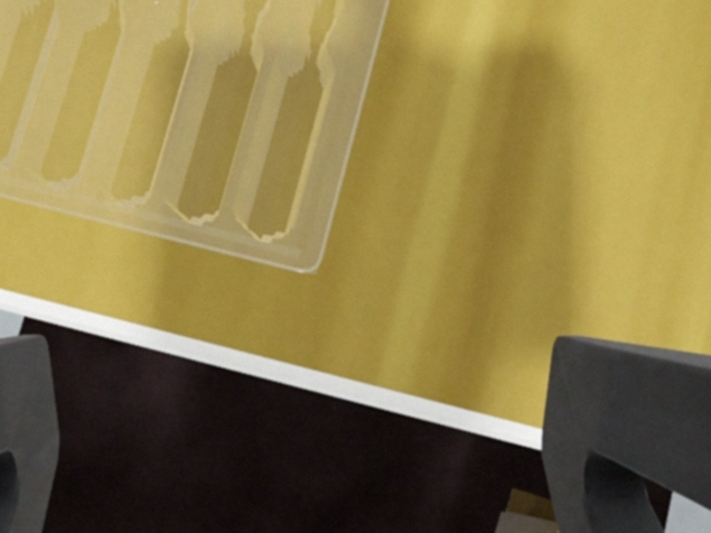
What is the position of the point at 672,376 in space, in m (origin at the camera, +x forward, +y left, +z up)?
(0.070, -0.023, -0.008)

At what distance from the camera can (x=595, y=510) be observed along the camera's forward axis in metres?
0.087

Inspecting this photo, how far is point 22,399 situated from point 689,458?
5.9 centimetres

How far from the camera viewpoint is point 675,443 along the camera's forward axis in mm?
69

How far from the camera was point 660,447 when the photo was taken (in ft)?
0.235

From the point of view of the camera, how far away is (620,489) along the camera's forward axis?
0.289 feet

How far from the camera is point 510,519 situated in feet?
2.207

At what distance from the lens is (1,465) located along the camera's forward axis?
3.33 inches

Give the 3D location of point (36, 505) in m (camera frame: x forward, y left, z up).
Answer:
(0.091, 0.032, -0.024)

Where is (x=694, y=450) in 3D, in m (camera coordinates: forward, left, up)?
(0.066, -0.024, -0.013)

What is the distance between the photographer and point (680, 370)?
0.068m

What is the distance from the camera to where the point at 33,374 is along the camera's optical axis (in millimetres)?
91

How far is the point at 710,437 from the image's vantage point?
0.064 m
